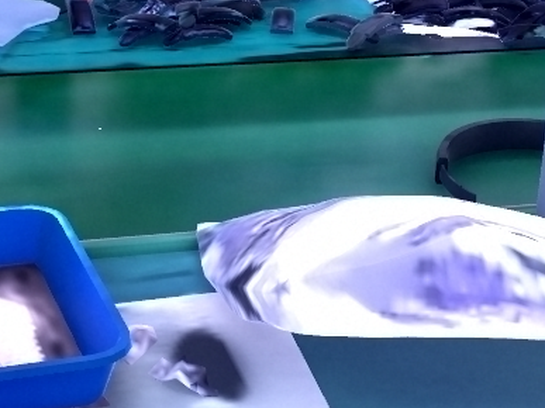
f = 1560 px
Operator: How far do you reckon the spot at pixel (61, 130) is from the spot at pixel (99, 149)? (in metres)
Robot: Roughly 0.06 metres.
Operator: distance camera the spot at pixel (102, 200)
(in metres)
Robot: Roughly 1.25 metres.
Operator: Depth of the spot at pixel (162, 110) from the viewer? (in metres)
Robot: Roughly 1.43 metres.
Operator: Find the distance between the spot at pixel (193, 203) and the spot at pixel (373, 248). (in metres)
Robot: Roughly 0.31 metres.
